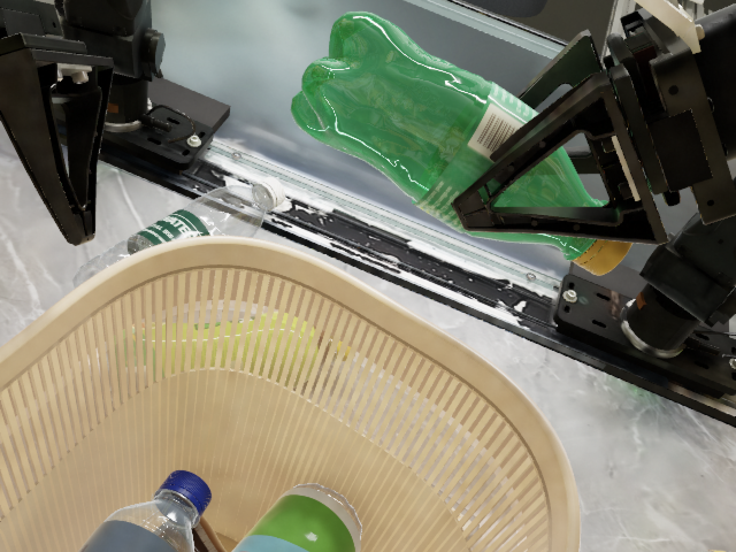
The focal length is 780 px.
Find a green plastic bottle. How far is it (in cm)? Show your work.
Position in the image: (419, 133)
Endpoints: (418, 206), (494, 83)
Apparent size = sqrt((494 - 418)**2 + (206 - 83)**2) = 145 px
Real size ~ 6.0 cm
Distance = focal length * real size / apparent size = 780 * 6.0 / 145 = 32.3 cm
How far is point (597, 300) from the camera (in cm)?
81.9
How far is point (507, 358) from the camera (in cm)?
77.3
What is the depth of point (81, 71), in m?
0.317
